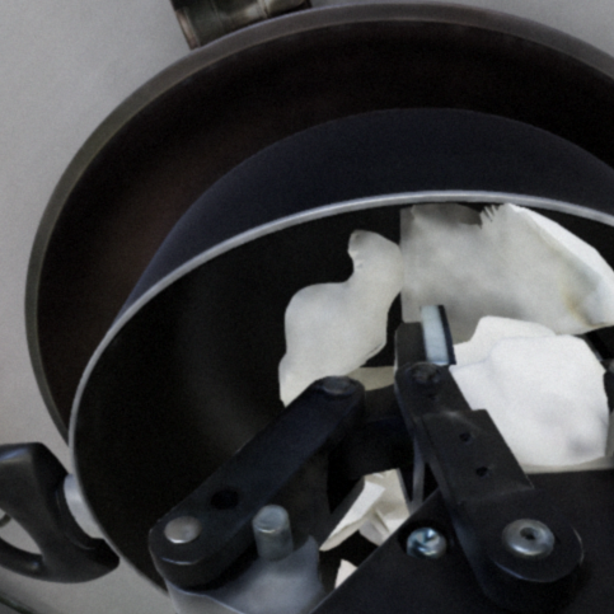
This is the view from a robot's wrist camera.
<question>Checking: how far is the point at x=556, y=95 from my camera right now? Give it in centimetres.</question>
<answer>About 18.5 cm.</answer>
<question>How much distance separates the camera from the point at x=404, y=384? Give it in centimetres.</question>
<answer>About 11.6 cm.</answer>
<question>Judge whether the point at x=238, y=282 lies more than 12 cm away from the camera. Return a boolean.</question>
<answer>True</answer>
<question>Say which is nearer to the lens: the point at x=144, y=190 or the point at x=441, y=596.</question>
<answer>The point at x=441, y=596.</answer>
<question>Out of the point at x=20, y=553 and the point at x=332, y=68, which one is the farther away?</question>
<answer>The point at x=20, y=553.</answer>
<question>Measure the straight-line distance from the point at x=238, y=282 to the point at x=332, y=68. Give it in centimetres.</question>
<answer>About 10.3 cm.</answer>
